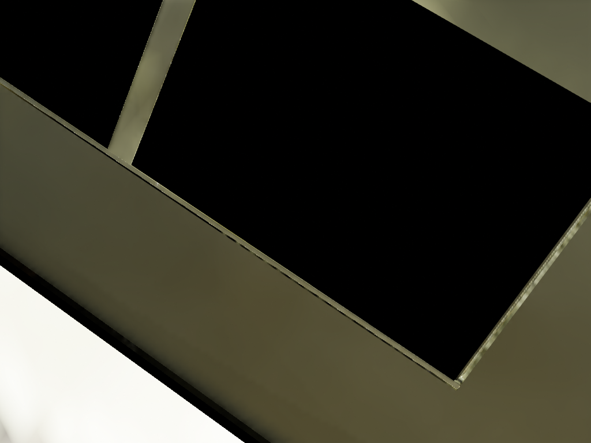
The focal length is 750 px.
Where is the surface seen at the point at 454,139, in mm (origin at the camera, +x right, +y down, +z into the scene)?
(594, -305, 2817)

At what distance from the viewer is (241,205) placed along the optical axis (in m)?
3.255

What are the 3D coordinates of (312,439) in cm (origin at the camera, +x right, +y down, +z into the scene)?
(7.9, 100.8, 348.3)

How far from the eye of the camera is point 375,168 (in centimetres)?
297.0

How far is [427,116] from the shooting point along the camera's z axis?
283.0 cm

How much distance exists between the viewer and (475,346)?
3036mm

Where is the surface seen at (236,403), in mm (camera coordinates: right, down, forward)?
(-281, 866, 3590)

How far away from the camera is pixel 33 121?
3.545m

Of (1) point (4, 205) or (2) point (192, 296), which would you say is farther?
(1) point (4, 205)

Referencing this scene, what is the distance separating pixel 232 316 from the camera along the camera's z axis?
3444 millimetres

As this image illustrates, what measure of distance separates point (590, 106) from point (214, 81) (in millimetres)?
1460

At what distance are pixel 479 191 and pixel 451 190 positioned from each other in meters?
0.106

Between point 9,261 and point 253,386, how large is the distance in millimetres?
1408

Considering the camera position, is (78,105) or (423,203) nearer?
(423,203)

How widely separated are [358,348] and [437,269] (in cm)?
52.1

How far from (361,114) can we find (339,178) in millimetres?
280

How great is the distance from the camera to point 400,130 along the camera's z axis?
2886 millimetres

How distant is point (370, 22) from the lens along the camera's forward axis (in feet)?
9.200

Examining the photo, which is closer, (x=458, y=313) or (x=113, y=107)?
(x=458, y=313)

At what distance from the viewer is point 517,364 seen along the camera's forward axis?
2.987 metres

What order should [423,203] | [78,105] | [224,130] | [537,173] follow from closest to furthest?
[537,173] → [423,203] → [224,130] → [78,105]

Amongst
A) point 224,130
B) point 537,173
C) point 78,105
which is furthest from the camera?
point 78,105

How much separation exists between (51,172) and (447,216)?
74.27 inches
